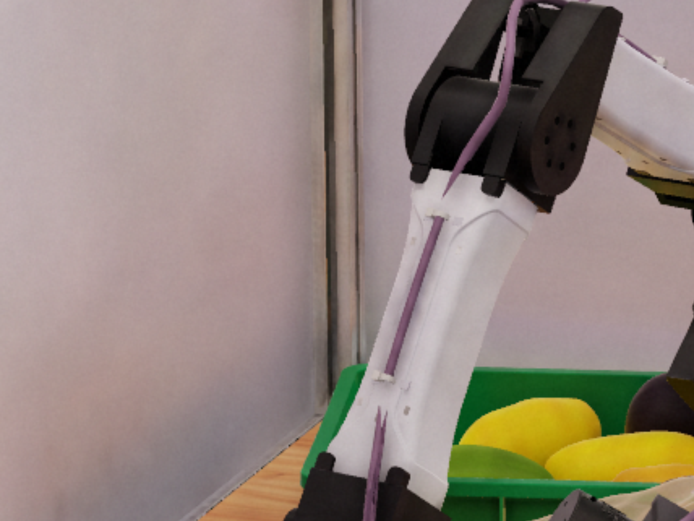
How far away from the viewer does the surface at (x=634, y=146) sit (cm)? Roughly is fine. Spell it out.

three hundred eighty-nine centimetres

What's the depth of the surface at (x=540, y=65) in this frame (cm)? Roughly is fine. Spell it out.

three hundred seventy-five centimetres

For this image, determine the depth of the surface at (x=599, y=489). Answer in cm. Roughly is fine. Spell it out.

four hundred three centimetres

Determine the distance from the surface at (x=514, y=229) to the surface at (x=599, y=489). Answer in cm. Roughly is fine. Spell it out.

thirty-three centimetres

Work out how far the surface at (x=540, y=65) is from the surface at (x=634, y=146). Answer in cm. Roughly is fine. Spell it out.

fifteen centimetres

Estimate the distance between the camera and the surface at (x=527, y=439). Answer in cm. Roughly is fine. Spell it out.

four hundred seventeen centimetres

I'd like the distance from the camera to the surface at (x=443, y=354). Answer in cm. Roughly is fine. Spell it out.

three hundred seventy-two centimetres

What is the direct line distance between the surface at (x=608, y=385) and the surface at (x=443, y=354) (cm)? Roughly is fine. Spell it out.

fifty-five centimetres

